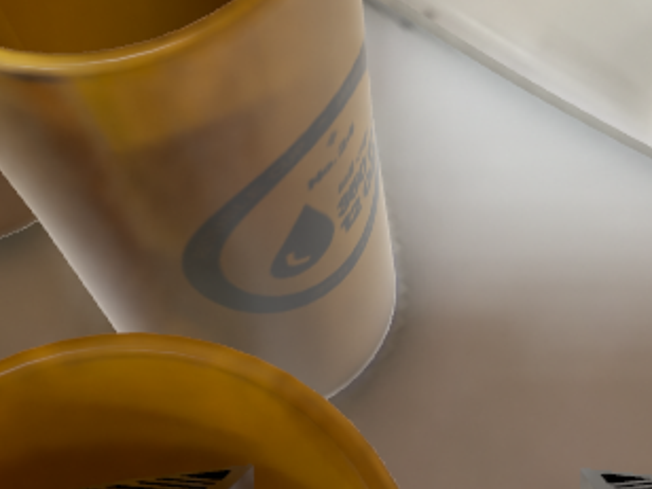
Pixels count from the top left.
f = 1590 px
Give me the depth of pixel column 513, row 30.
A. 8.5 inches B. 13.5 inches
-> B. 13.5 inches
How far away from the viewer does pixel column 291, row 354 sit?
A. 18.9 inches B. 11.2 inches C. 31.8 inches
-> B. 11.2 inches
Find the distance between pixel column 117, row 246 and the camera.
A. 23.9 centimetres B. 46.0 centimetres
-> A. 23.9 centimetres
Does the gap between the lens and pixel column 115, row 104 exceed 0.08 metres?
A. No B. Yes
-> B. Yes
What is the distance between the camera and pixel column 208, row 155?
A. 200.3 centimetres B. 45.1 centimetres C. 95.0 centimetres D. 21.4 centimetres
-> D. 21.4 centimetres
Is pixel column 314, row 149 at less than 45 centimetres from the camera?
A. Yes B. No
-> A. Yes
